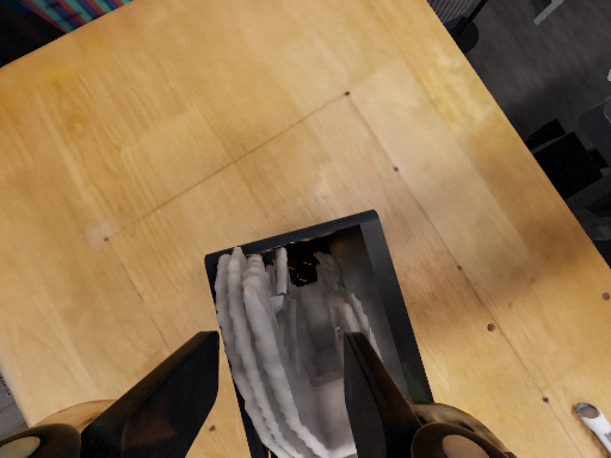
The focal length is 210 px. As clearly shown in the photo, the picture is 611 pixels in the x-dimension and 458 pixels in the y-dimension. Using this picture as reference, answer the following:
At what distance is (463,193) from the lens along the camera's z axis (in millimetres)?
234

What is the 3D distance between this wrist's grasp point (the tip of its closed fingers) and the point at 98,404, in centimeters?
4.5

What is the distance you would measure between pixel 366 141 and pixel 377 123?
24 millimetres

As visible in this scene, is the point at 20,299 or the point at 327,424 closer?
the point at 327,424

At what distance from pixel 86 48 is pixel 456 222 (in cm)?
45.3

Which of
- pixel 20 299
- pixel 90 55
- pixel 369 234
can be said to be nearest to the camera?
pixel 369 234

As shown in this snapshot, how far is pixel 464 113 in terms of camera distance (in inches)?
9.49

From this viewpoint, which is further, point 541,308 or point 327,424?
point 541,308

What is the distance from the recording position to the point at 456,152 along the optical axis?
0.24 m

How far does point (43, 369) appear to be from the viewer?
0.21 meters

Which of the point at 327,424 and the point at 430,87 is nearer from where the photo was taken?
the point at 327,424

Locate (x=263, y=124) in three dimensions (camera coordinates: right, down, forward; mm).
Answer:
(-47, -116, 235)

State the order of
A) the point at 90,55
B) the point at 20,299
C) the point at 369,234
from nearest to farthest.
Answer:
the point at 369,234 < the point at 20,299 < the point at 90,55

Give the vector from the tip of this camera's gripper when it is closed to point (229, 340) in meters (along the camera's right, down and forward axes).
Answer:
(-0.016, -0.008, -0.004)

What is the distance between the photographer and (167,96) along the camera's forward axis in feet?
0.77

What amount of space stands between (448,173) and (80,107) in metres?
0.41

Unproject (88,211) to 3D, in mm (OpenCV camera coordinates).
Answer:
(-229, -18, 224)

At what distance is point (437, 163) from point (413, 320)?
0.17 m

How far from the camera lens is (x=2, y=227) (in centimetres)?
22.1

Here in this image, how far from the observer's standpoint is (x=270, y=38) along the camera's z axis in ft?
0.80

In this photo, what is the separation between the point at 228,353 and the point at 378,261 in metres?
0.07

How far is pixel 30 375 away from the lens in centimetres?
21.2

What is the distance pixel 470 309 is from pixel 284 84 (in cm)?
31.8

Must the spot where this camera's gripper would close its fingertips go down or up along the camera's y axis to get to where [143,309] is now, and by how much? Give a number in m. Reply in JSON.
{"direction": "down", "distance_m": 0.040}

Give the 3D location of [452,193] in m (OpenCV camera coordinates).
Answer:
(0.162, -0.039, 0.234)

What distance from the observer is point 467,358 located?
0.727 ft

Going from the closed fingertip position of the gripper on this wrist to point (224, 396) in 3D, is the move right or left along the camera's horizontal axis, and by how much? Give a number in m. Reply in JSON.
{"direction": "left", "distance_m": 0.073}
